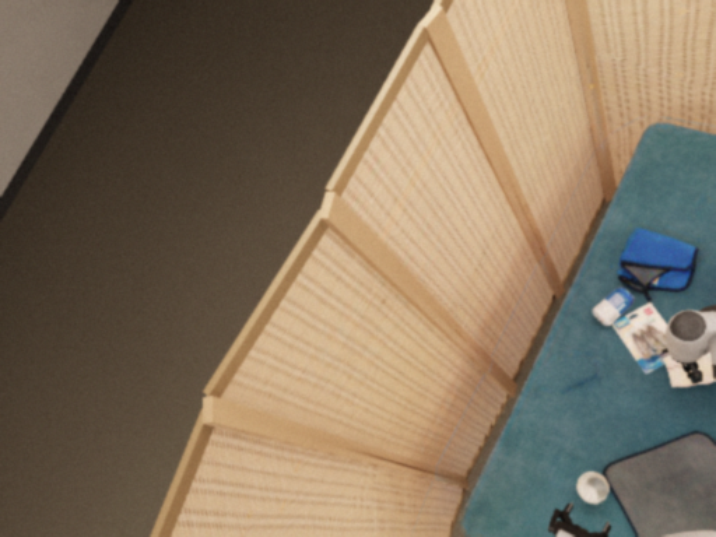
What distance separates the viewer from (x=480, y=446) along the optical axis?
8.504ft

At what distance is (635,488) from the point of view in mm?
1756

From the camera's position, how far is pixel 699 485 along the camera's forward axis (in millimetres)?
1701

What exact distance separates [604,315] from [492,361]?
50.5 centimetres

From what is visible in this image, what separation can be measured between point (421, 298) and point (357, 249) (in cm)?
37.5

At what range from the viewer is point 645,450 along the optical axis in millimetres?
1776

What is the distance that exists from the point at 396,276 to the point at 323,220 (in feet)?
1.107

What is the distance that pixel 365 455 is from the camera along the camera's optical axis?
1.704m

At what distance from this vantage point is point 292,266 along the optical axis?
1.166 metres

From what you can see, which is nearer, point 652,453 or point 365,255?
point 365,255

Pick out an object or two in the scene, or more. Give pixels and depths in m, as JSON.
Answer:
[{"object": "whitish round container", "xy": [597, 492], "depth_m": 1.787}]

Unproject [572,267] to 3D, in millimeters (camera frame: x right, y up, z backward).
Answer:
(881, 3, -2709)

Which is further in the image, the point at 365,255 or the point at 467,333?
the point at 467,333

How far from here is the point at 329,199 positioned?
117.5cm

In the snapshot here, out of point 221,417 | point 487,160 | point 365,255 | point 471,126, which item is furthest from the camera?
point 487,160

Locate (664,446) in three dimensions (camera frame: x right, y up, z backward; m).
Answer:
(0.819, -0.476, -1.762)

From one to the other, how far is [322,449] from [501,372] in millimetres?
1109

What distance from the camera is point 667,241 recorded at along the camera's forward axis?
192.1 centimetres
